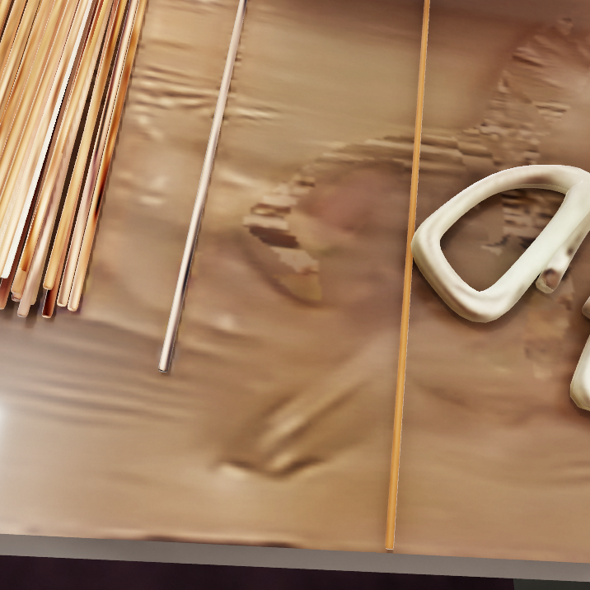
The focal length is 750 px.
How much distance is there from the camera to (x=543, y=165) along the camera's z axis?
260 millimetres

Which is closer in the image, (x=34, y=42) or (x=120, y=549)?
(x=120, y=549)

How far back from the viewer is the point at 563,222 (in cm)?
24.9

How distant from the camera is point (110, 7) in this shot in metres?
0.261

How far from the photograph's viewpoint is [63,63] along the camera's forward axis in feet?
0.777

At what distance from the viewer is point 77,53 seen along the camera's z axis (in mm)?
251

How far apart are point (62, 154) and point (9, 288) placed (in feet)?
0.151

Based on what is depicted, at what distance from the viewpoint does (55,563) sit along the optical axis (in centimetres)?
85.0

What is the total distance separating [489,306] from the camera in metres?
0.228

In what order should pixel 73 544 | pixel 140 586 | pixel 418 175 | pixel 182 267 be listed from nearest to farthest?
pixel 73 544 → pixel 182 267 → pixel 418 175 → pixel 140 586

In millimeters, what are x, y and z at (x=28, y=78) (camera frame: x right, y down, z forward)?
(-83, -67, 232)

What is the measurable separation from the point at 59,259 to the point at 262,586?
75.5 centimetres

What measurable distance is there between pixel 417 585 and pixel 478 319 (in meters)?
0.773

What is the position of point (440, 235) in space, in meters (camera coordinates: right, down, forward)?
(0.046, -0.019, 0.238)

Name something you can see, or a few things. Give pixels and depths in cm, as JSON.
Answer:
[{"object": "bamboo skewer", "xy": [37, 152], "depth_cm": 22.0}, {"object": "thin wooden skewer", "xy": [418, 138], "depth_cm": 26.3}, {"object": "single skewer", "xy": [175, 305], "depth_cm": 21.5}]

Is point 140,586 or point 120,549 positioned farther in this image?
point 140,586

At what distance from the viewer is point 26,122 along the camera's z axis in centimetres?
22.4

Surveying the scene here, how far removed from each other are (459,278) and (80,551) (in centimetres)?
13.4
